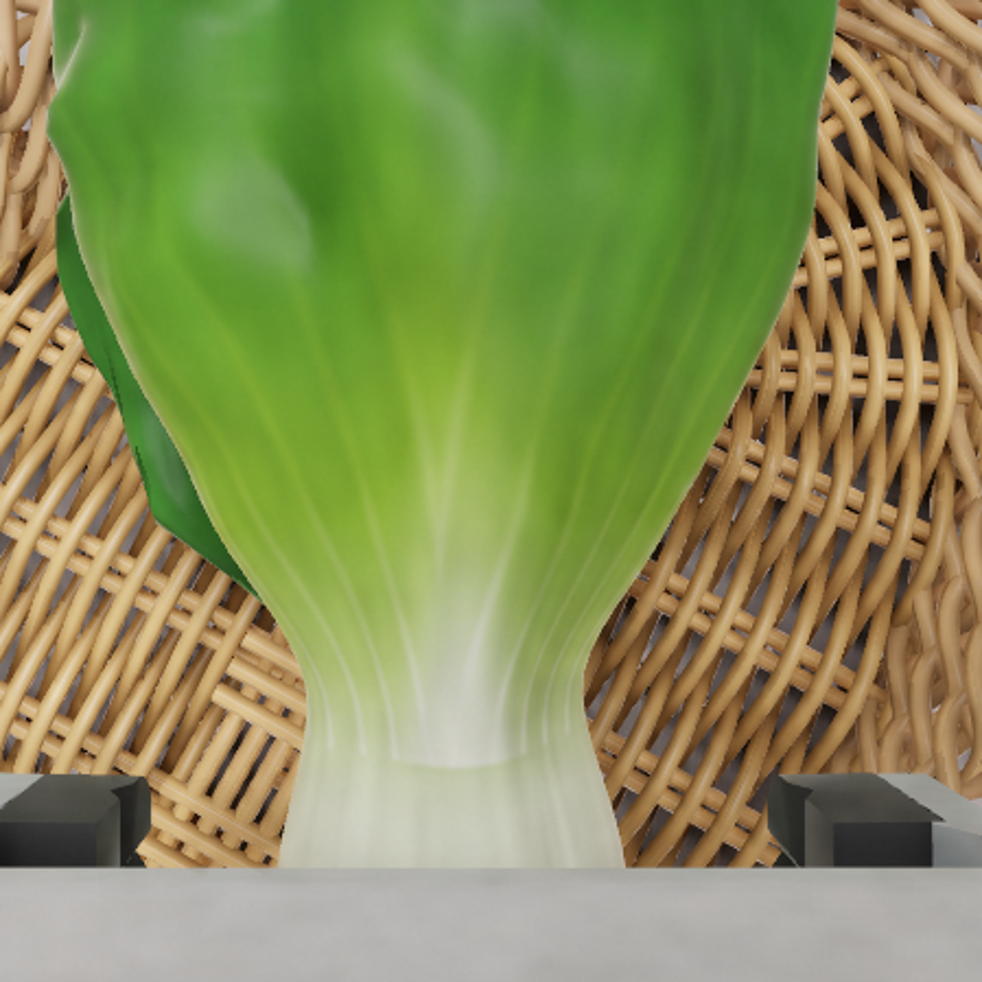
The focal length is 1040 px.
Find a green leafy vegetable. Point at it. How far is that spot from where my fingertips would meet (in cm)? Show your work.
Where the fingertips would meet: pixel (459, 846), depth ~ 10.6 cm
Green leafy vegetable: pixel (342, 73), depth ~ 11.2 cm
Ahead = object depth - fingertip depth = 11.2 - 10.6 = 0.6 cm
Right of the fingertips ~ -1.2 cm
Down from the fingertips ~ -8.1 cm
Straight-line distance = sqrt(ahead**2 + right**2 + down**2) = sqrt(0.6**2 + (-1.2)**2 + (-8.1)**2) = 8.2 cm
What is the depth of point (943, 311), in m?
0.175
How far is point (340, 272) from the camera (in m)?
0.117
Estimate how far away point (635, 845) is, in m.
0.173
